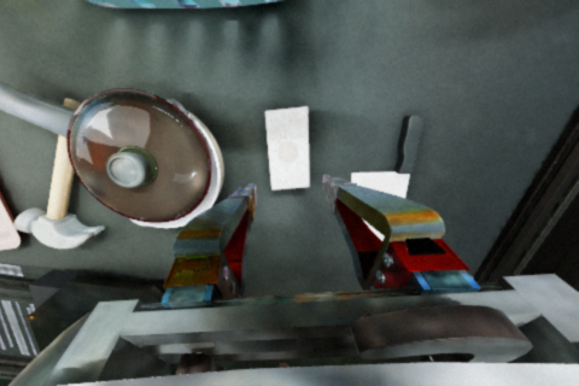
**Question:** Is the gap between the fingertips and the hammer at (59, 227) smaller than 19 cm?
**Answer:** No.

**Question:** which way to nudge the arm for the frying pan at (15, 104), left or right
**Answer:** Left.

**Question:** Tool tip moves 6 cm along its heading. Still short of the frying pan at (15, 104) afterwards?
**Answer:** No.

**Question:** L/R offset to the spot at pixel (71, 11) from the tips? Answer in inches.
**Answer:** 7.1 in to the left.

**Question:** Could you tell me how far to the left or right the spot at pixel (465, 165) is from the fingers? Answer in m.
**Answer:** 0.182 m to the right.

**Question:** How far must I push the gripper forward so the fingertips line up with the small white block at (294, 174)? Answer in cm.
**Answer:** 2.5 cm.

